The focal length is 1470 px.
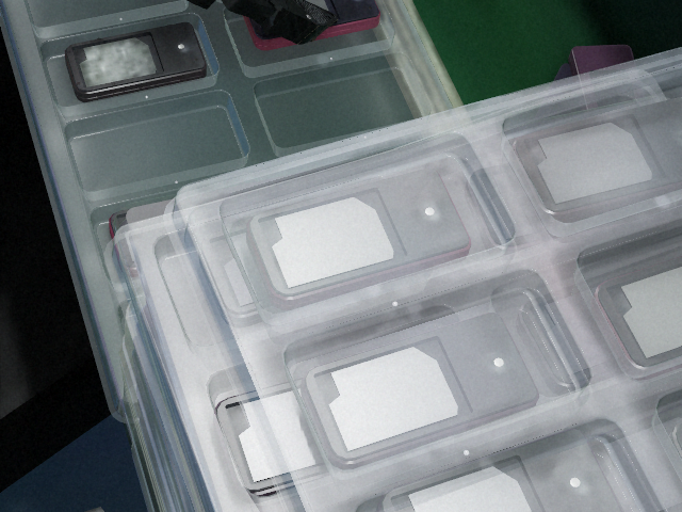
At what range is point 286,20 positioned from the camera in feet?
3.80

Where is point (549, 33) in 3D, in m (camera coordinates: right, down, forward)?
(0.186, -0.198, 1.310)

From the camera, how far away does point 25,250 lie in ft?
5.38

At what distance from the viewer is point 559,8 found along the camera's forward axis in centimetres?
132.7

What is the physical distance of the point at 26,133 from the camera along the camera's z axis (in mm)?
1724

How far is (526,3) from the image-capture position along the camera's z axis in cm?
132.7

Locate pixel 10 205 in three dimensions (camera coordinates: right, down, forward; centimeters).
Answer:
(-37.6, -5.8, 166.9)

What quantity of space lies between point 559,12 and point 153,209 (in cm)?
63.0

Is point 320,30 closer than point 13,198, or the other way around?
point 320,30

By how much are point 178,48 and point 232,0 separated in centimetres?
11.3

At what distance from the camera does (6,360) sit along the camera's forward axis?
5.129 feet

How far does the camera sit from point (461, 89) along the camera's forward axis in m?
1.27

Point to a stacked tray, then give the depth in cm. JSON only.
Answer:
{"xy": [132, 392], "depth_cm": 90.4}

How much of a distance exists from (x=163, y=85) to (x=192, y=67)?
0.03 m

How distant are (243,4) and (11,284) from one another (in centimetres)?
61.4

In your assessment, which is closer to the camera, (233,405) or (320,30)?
(233,405)

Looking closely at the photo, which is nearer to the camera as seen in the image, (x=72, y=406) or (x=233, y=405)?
(x=233, y=405)

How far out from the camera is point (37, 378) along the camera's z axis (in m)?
1.56
